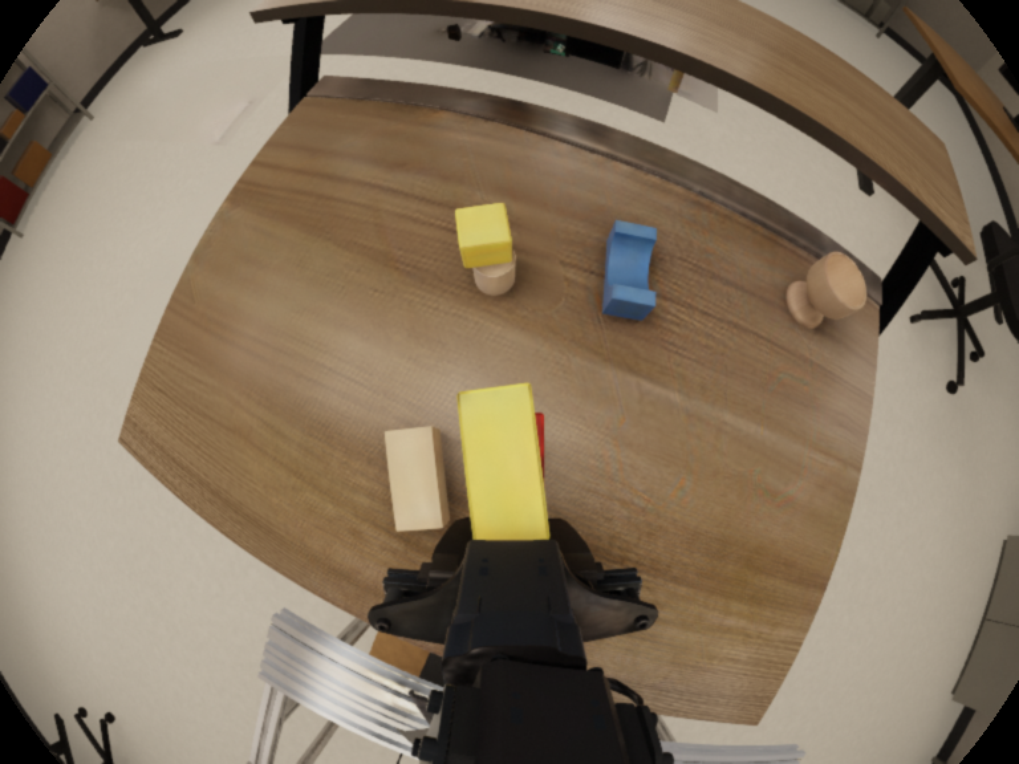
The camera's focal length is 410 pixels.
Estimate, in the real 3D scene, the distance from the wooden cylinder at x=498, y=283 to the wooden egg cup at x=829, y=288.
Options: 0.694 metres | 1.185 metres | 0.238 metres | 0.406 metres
0.238 metres
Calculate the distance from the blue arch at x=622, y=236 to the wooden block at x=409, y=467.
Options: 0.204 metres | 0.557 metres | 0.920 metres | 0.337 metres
0.204 metres
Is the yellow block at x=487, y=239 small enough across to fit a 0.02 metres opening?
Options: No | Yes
No
